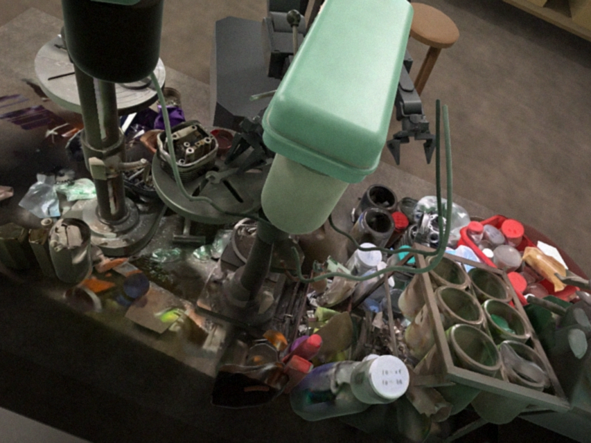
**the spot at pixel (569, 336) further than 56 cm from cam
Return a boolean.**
True

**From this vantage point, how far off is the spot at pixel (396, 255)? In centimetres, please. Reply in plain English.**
That's 145.5 cm.

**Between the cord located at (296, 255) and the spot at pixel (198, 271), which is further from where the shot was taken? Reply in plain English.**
That's the spot at pixel (198, 271).

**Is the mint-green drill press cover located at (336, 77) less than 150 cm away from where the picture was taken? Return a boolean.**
True

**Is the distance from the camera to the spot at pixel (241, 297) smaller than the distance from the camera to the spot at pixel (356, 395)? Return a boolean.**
False

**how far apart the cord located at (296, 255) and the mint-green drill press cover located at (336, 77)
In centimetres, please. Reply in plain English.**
Looks like 41.8 cm.

